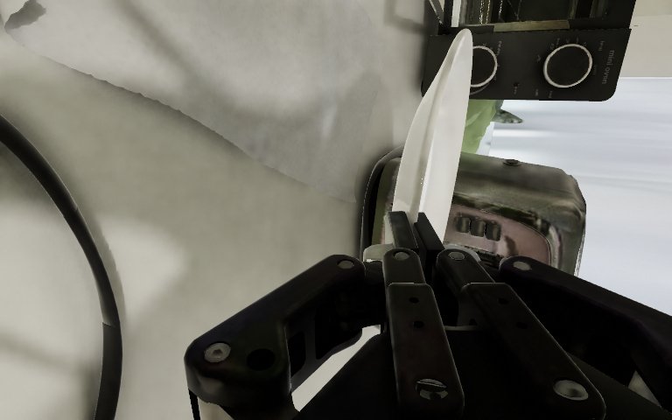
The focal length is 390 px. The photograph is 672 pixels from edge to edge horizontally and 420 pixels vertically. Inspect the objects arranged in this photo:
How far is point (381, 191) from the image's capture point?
1.129 ft

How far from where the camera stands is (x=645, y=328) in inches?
3.59

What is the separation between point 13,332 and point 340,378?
112 millimetres

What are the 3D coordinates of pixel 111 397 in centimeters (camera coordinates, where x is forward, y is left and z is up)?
(14.8, 8.6, -7.2)

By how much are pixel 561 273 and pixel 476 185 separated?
0.224m

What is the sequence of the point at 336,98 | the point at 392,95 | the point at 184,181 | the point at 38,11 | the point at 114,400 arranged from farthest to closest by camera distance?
the point at 392,95
the point at 336,98
the point at 184,181
the point at 114,400
the point at 38,11

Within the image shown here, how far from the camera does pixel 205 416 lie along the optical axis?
84 millimetres

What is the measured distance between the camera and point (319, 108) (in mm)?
261

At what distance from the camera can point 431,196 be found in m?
0.288

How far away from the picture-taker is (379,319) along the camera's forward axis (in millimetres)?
121

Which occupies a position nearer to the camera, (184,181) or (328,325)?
(328,325)

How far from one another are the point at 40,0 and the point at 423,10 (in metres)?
0.416

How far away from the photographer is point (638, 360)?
0.297 feet

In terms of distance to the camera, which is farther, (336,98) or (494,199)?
(494,199)

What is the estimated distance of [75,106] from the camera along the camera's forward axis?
0.422 feet

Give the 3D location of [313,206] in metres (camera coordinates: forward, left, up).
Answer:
(0.285, 0.016, 0.002)

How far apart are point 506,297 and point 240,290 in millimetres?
161

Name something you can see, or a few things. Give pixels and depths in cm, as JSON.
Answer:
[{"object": "white plate", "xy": [438, 119], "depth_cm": 25.6}]
